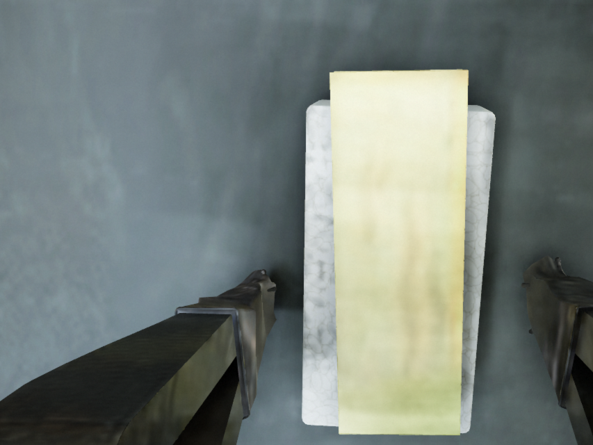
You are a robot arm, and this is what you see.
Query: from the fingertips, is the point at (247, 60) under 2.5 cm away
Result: No
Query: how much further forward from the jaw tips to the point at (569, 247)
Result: 1.0 cm
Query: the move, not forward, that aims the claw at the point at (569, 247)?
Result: Right by 4.0 cm and up by 0.4 cm
